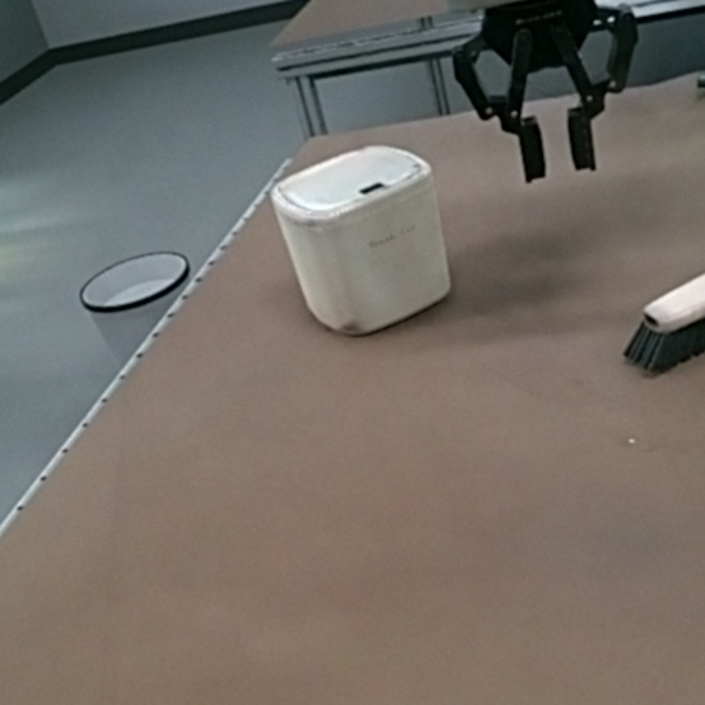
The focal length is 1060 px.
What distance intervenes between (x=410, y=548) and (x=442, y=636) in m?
0.09

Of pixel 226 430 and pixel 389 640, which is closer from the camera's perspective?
pixel 389 640

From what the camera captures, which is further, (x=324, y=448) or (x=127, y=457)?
(x=127, y=457)

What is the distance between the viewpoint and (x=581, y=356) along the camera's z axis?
2.862 feet

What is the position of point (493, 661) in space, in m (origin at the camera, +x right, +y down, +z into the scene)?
(0.082, 0.180, 0.616)

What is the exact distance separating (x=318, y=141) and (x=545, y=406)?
785mm

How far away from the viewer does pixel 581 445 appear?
771mm

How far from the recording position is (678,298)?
829 mm

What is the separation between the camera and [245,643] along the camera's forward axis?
676mm

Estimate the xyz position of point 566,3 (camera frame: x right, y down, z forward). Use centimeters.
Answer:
(15.3, -24.9, 76.8)

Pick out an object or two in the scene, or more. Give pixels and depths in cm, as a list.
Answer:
- white bin [351, 203]: 92.2 cm

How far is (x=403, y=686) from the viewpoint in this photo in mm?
616

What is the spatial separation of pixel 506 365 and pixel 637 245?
8.64 inches

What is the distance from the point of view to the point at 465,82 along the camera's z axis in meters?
0.80

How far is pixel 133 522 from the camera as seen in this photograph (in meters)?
0.82

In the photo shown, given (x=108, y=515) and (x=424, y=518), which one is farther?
(x=108, y=515)

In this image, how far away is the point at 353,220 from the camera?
922 mm

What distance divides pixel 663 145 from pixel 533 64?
46.2 centimetres
